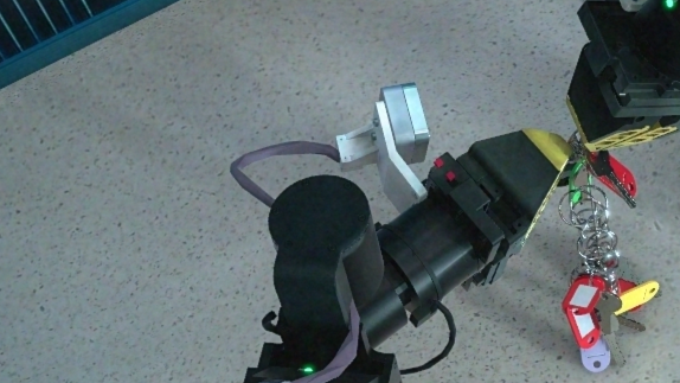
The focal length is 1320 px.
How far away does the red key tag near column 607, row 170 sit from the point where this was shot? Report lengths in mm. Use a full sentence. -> The estimated depth of the red key tag near column 607, row 170 from the camera is 828 mm.
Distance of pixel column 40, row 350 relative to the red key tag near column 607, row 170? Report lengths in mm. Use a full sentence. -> The segment joining the red key tag near column 607, row 170 and pixel column 40, row 350 has a length of 507 mm.
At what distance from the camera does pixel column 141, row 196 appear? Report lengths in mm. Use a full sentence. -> The picture puts pixel column 141, row 196 at a depth of 1155 mm.
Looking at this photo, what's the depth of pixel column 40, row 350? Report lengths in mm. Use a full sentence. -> The distance from the camera to pixel column 40, row 350 is 1089 mm.
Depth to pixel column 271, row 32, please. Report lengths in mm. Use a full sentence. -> The estimated depth of pixel column 271, row 32 from the camera is 1230 mm.
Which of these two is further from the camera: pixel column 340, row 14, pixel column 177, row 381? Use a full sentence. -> Of the two, pixel column 340, row 14 and pixel column 177, row 381, the farther is pixel column 340, row 14.
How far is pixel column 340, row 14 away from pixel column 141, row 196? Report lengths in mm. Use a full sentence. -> The distance separating pixel column 340, row 14 and pixel column 141, row 196 is roughly 250 mm.
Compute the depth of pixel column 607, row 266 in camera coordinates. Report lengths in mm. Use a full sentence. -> The camera depth at pixel column 607, row 266 is 1020 mm.
